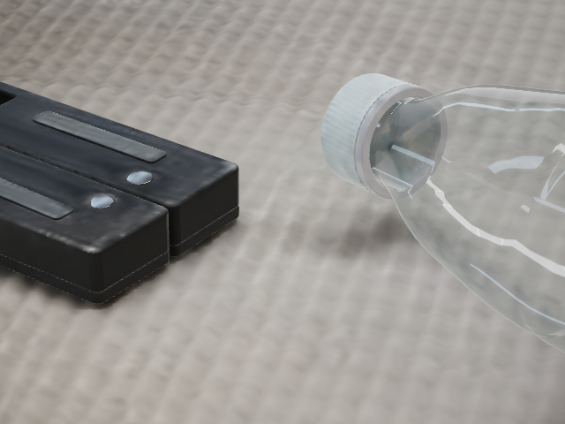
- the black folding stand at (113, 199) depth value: 0.571 m.
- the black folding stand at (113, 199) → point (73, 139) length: 0.038 m.
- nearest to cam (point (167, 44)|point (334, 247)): Point (334, 247).
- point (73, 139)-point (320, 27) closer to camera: Point (73, 139).
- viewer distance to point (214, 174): 0.583 m.
